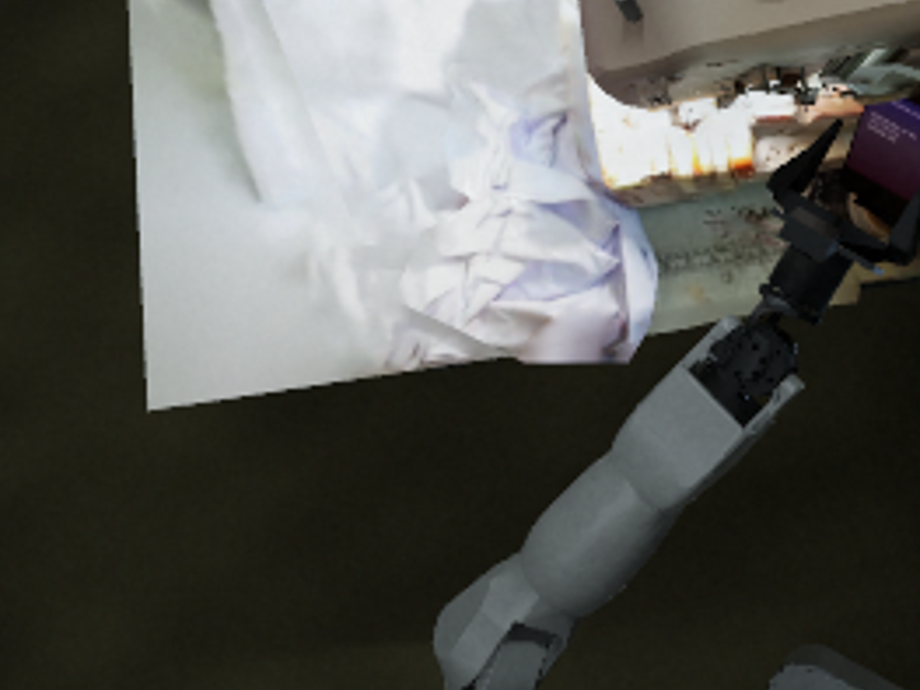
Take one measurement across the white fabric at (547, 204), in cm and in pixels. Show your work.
Real span ~ 30.5 cm
Edge pixels: (512, 356), (580, 66)
Span in the image = sqrt((580 - 512)**2 + (356 - 66)**2) = 298 px
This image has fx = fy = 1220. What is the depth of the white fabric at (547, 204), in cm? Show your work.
Depth = focal length * real span / span in the image = 1220 * 30.5 / 298 = 124.9 cm
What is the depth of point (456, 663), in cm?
122.7
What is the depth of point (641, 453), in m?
1.11
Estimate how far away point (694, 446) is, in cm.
109.0
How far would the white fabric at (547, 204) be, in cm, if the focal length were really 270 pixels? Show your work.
Depth = focal length * real span / span in the image = 270 * 30.5 / 298 = 27.6 cm
